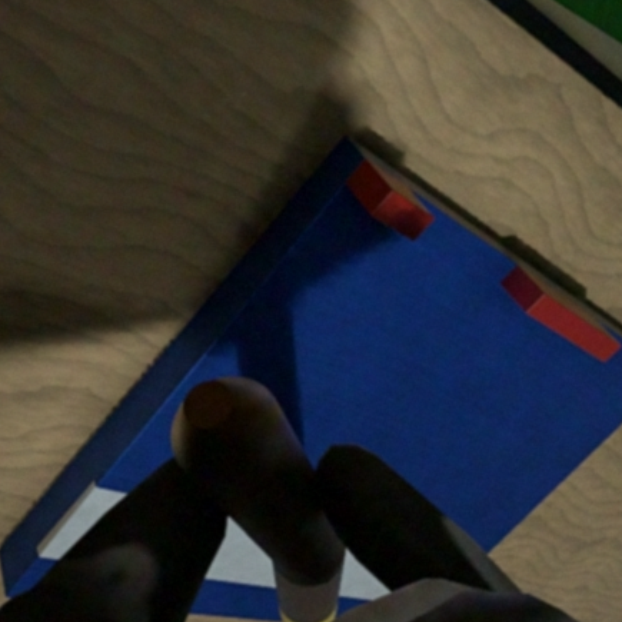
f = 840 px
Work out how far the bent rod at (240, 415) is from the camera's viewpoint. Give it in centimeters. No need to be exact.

The camera is separated from the bent rod at (240, 415) by 8 centimeters.

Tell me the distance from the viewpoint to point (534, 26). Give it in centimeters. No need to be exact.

Point (534, 26) lies at roughly 15 centimeters from the camera.

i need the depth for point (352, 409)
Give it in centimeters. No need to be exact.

From where the picture was taken, point (352, 409) is about 20 centimeters away.

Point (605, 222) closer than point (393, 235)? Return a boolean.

false

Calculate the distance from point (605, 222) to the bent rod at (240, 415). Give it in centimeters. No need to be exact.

In the real scene, point (605, 222) and the bent rod at (240, 415) are separated by 15 centimeters, point to point.

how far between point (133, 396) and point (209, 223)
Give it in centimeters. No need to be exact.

In the real scene, point (133, 396) and point (209, 223) are separated by 4 centimeters, point to point.

